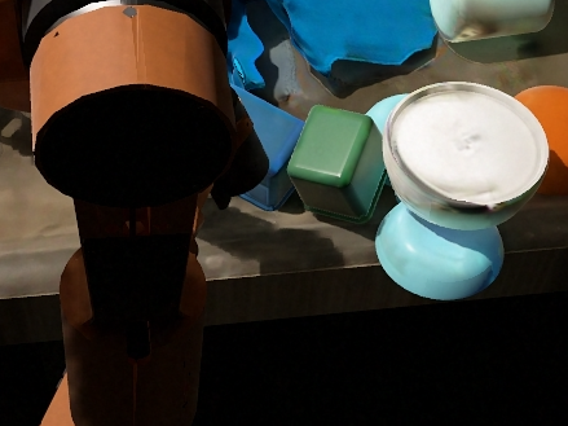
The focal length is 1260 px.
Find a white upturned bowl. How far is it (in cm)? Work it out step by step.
Position in the image: (463, 143)
Opposite edges: (383, 156), (549, 156)
Size in pixels = 549 - 383 = 166 px
Real size ≈ 14.0 cm
Distance = focal length · real size / size in pixels = 1260 · 14.0 / 166 = 106.3 cm
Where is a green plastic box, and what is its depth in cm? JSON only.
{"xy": [334, 150], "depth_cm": 104.6}
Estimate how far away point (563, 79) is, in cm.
122.5
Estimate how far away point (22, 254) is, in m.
1.042
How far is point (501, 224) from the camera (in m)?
1.112
